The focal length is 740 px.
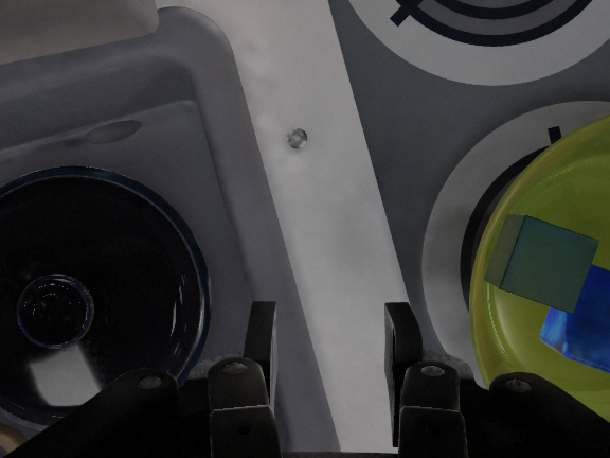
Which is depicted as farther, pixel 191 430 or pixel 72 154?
pixel 72 154

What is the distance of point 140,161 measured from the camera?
33.8cm

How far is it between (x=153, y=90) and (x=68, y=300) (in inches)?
3.68

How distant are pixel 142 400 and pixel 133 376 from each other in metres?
0.010

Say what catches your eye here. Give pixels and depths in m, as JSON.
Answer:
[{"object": "blue block", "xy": [608, 315], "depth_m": 0.242}, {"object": "green block", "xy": [535, 260], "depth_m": 0.234}]

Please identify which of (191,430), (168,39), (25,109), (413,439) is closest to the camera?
(413,439)

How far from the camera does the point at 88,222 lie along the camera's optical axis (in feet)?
1.058

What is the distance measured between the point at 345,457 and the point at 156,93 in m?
0.212

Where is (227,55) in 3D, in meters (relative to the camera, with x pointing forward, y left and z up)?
(0.262, 0.027, 0.061)

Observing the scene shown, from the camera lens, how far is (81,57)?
10.33 inches

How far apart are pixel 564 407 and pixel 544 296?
0.304 ft

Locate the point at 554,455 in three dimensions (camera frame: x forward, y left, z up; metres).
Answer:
(0.150, -0.051, -0.046)

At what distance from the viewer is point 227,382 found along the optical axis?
15.6 cm

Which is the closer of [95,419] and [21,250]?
[95,419]

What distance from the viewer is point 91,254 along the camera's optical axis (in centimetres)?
32.2

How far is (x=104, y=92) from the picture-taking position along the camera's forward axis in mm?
288

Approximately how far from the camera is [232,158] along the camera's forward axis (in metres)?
0.263

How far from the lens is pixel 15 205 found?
0.324m
